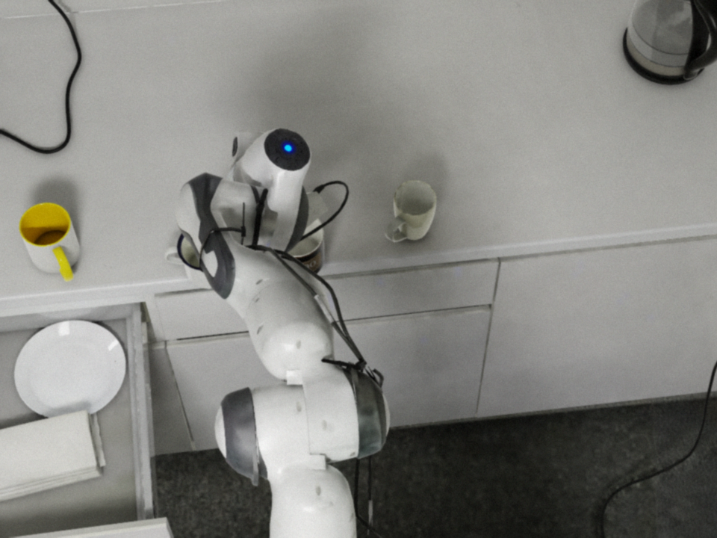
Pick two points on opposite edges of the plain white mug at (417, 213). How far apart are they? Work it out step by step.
True size ≈ 6.8 cm
Opposite edges: (393, 208), (433, 217)
Size in pixels = √((433 - 393)² + (217 - 208)²) = 41 px
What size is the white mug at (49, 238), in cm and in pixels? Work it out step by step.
True size ≈ 12.6 cm
Opposite edges: (38, 204), (62, 276)
Size in pixels = √((62 - 38)² + (276 - 204)²) = 76 px
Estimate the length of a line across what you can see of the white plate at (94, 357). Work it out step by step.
True size ≈ 19.0 cm
Opposite edges: (14, 372), (126, 363)
Size in pixels = √((126 - 14)² + (372 - 363)²) = 112 px
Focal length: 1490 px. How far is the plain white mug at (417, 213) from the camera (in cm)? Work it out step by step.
Distance from the camera = focal length × true size / size in pixels = 1490 × 6.8 / 41 = 247.1 cm
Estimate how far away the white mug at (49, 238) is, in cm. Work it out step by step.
Distance from the camera = focal length × true size / size in pixels = 1490 × 12.6 / 76 = 247.0 cm
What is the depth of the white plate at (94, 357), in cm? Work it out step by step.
Distance from the camera = focal length × true size / size in pixels = 1490 × 19.0 / 112 = 252.8 cm
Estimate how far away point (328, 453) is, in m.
1.86
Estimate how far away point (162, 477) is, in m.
3.26
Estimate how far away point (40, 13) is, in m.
2.72
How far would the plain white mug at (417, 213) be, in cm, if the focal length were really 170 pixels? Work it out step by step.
Distance from the camera = focal length × true size / size in pixels = 170 × 6.8 / 41 = 28.2 cm
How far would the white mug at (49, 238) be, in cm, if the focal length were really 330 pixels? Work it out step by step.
Distance from the camera = focal length × true size / size in pixels = 330 × 12.6 / 76 = 54.7 cm
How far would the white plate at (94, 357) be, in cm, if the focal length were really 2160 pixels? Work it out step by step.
Distance from the camera = focal length × true size / size in pixels = 2160 × 19.0 / 112 = 366.4 cm
